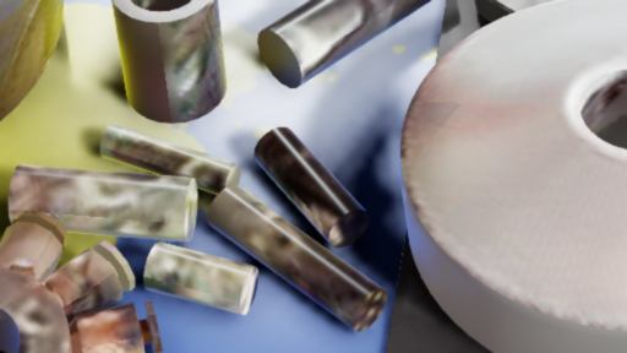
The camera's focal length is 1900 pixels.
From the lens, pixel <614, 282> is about 417 mm away.
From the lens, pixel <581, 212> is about 425 mm away.
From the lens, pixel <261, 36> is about 504 mm away.
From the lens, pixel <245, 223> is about 461 mm away.
